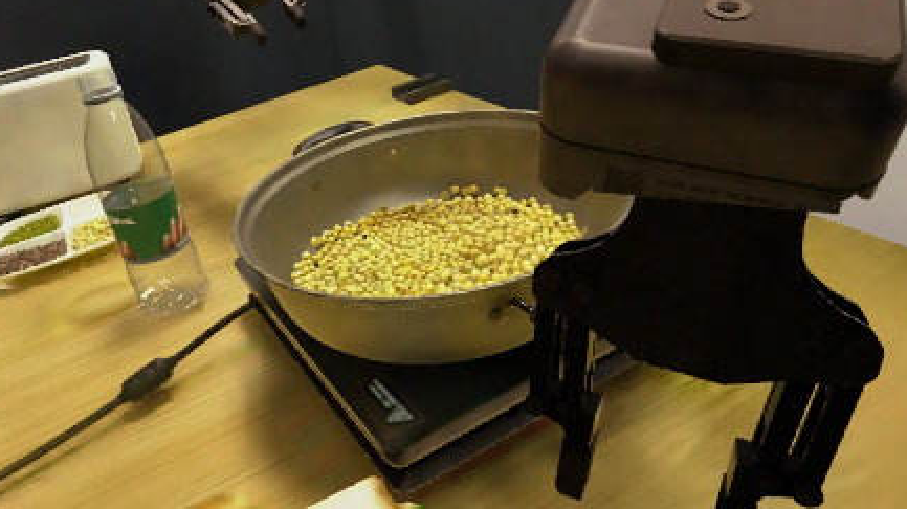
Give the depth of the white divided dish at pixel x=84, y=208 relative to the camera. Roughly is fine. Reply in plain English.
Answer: Depth: 36in.
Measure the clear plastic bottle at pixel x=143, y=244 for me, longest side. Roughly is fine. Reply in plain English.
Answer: My estimate is 9in.
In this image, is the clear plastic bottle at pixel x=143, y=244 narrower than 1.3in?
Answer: No.
